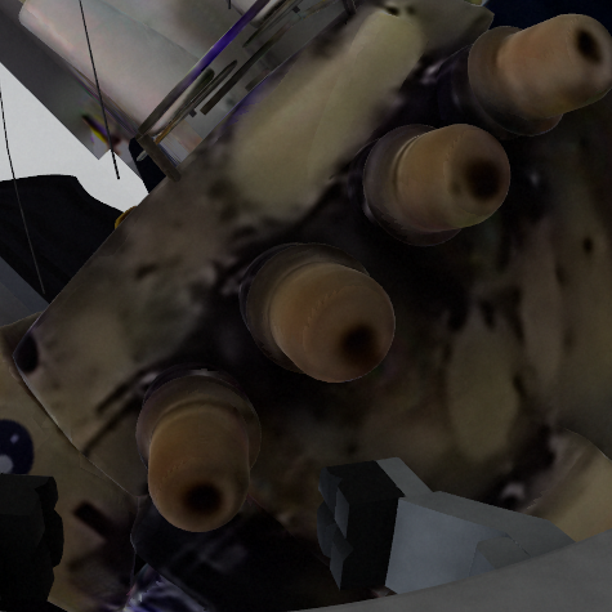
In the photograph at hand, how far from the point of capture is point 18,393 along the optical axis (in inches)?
4.96

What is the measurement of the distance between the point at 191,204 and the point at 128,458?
6.9 cm

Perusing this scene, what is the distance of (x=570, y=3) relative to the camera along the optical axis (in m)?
0.437

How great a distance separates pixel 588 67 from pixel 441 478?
110 millimetres

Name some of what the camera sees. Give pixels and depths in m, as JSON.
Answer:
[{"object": "tapered cylinder", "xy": [199, 410], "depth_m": 0.098}]

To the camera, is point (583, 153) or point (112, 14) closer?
point (583, 153)

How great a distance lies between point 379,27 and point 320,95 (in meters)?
0.027

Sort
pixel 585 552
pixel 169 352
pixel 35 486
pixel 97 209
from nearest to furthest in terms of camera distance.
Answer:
pixel 585 552 < pixel 35 486 < pixel 169 352 < pixel 97 209

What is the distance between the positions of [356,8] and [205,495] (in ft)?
0.429

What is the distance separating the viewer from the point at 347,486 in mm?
81

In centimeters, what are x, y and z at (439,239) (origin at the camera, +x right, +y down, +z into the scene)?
(3.1, -1.5, 11.3)

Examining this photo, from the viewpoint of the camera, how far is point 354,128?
123 mm

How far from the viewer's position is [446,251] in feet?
0.411

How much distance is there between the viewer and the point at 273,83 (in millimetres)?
128

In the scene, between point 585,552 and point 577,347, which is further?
point 577,347

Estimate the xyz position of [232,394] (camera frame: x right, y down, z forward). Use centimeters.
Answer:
(-1.6, 1.9, 10.8)

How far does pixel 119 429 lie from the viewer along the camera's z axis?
0.401 feet

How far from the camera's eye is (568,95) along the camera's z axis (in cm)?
8.9
